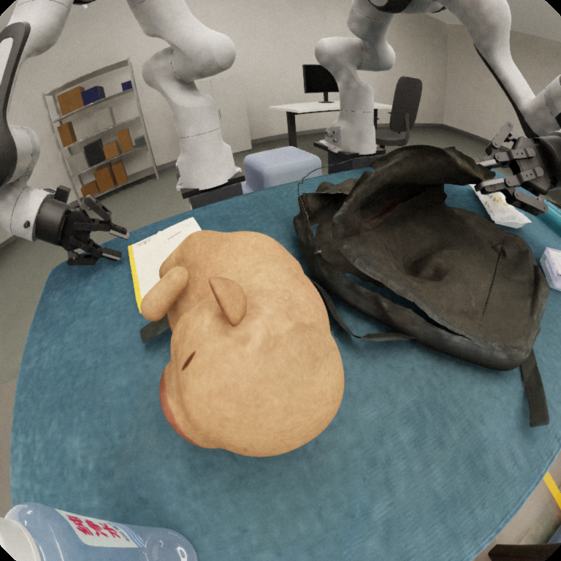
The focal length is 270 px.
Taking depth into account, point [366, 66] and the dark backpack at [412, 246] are 0.655m apart.
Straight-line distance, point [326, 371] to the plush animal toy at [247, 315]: 0.048m.
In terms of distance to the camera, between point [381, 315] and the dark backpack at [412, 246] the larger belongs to the dark backpack at [412, 246].
